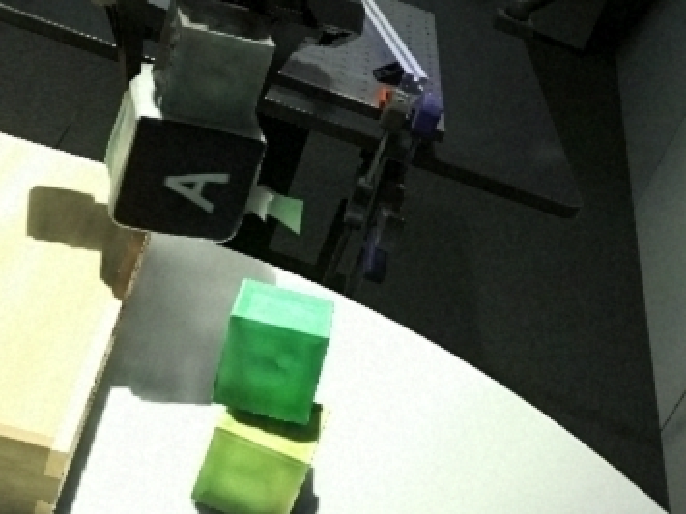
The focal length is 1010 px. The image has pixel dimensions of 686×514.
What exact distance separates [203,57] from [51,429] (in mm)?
219

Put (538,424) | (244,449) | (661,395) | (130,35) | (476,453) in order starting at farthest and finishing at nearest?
(661,395) → (538,424) → (476,453) → (130,35) → (244,449)

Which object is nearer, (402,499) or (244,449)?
(244,449)

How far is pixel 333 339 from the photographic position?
74.1 centimetres

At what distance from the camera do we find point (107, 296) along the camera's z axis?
0.601m

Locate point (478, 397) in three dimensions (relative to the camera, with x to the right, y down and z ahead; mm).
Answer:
(98, 101, 740)

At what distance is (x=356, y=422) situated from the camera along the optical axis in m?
0.668

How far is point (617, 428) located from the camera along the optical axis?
85.67 inches

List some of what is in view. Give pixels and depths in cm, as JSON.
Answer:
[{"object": "lime block", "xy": [273, 458], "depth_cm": 54.1}, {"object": "green block", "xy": [263, 364], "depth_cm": 54.3}, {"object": "grey block", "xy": [228, 55], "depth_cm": 56.9}]

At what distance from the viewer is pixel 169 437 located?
1.956 feet

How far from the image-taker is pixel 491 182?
0.976 meters

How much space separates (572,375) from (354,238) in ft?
2.014

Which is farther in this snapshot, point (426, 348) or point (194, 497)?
point (426, 348)

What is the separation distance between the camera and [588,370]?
2341 millimetres

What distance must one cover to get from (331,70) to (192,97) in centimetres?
48.2

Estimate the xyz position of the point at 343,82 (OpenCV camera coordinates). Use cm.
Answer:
(0.0, -17.7, 102.4)

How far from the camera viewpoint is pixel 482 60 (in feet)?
4.350

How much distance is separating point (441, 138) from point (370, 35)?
230mm
